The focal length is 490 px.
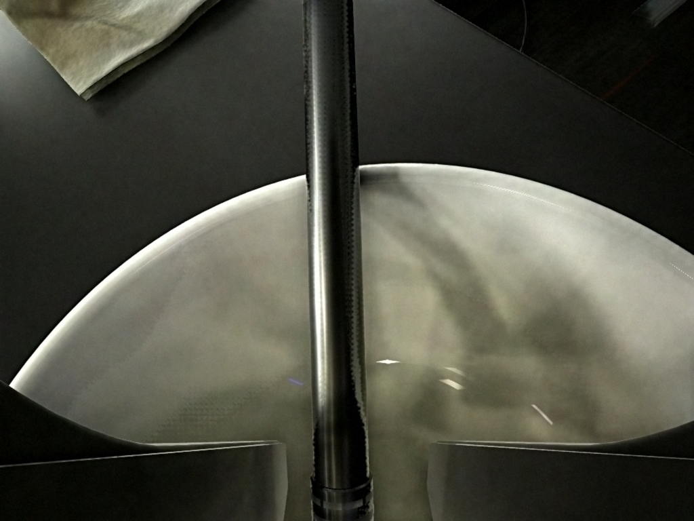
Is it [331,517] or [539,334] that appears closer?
[331,517]

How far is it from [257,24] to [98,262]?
4.81 inches

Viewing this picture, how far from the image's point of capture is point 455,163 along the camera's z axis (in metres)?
0.167

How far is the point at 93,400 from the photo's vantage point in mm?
91

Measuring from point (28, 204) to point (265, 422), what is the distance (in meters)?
0.134

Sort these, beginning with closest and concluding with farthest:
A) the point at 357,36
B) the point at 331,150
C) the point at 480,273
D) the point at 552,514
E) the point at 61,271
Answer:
the point at 552,514
the point at 331,150
the point at 480,273
the point at 61,271
the point at 357,36

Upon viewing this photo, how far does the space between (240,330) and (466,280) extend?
0.167ft

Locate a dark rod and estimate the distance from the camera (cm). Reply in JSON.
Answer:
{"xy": [338, 419], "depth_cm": 8.2}

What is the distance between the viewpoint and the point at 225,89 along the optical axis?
19.8 centimetres

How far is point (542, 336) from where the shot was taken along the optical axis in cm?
10.4

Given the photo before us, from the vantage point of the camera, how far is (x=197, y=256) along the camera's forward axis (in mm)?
93

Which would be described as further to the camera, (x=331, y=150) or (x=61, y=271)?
(x=61, y=271)

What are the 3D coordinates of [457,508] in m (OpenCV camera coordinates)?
(0.017, 0.037, 0.073)

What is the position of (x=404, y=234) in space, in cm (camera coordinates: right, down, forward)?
(1.2, -0.5, 10.0)

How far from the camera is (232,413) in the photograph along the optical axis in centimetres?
11.5

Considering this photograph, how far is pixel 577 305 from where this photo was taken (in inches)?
3.70

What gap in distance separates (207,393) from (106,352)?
2.7 cm

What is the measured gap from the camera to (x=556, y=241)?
0.087 meters
